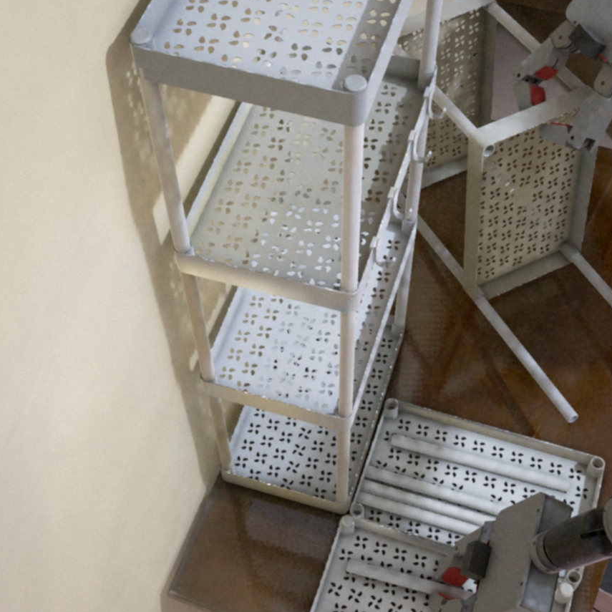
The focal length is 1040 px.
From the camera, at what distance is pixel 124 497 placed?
1181mm

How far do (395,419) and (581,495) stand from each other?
0.29 m

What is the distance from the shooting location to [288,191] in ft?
3.65

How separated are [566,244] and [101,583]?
899mm

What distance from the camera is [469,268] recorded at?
1.57 m

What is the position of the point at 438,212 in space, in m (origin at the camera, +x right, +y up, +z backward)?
(0.224, 0.159, -1.770)

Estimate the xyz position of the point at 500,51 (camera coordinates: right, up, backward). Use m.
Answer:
(0.560, 0.733, -3.012)

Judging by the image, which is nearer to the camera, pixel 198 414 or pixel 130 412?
pixel 130 412

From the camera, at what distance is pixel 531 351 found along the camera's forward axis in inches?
63.73

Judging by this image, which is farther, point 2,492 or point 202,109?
point 202,109

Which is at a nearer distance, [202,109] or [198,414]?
[202,109]

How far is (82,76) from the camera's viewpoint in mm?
802

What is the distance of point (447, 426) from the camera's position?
1.55 metres

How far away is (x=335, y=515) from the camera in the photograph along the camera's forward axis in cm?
148.2

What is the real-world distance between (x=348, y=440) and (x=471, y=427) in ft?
1.02

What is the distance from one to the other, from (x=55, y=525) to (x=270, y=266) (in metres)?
0.33

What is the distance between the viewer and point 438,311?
1.66 m

